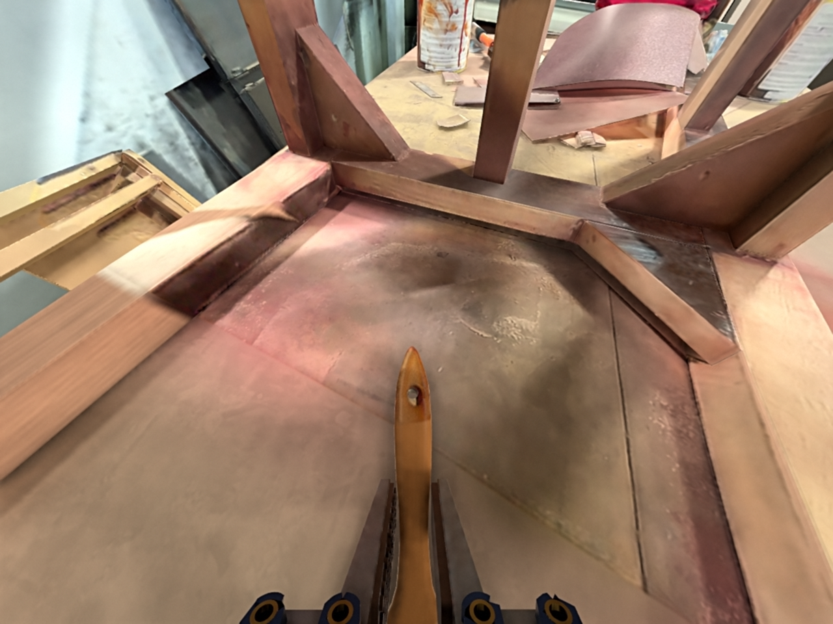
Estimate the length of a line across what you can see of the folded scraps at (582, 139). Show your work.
True span ~ 6.6 cm
Edge pixels: (560, 141), (603, 138)
Span in pixels = sqrt((603 - 560)**2 + (141 - 138)**2) = 43 px
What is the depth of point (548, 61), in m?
0.504
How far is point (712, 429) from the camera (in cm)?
16.0
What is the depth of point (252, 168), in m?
1.025
